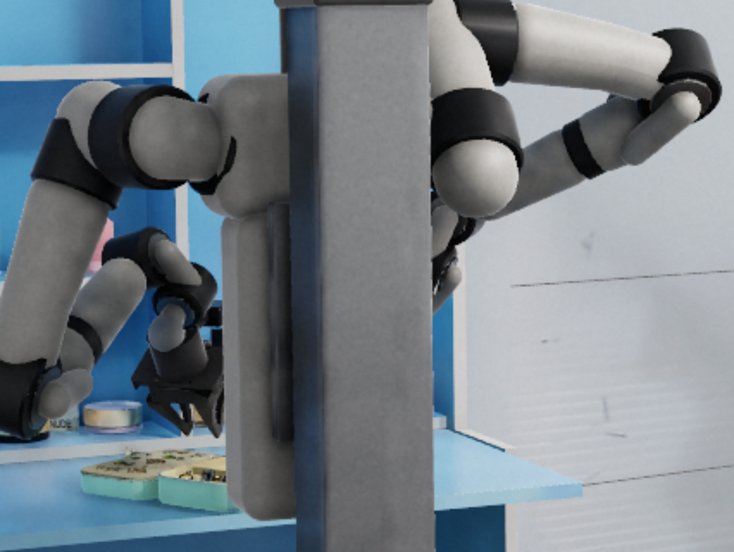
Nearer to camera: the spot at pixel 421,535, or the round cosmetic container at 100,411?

The spot at pixel 421,535.

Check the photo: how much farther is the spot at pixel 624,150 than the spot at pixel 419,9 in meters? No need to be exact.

Approx. 0.4 meters.

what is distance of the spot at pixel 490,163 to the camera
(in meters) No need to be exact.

Approx. 2.2 meters.

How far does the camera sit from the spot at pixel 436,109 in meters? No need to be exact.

Approx. 2.2 meters.

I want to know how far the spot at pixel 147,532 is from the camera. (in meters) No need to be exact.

Approx. 2.4 meters.

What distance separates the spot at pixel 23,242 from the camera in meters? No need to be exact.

Approx. 2.2 meters.

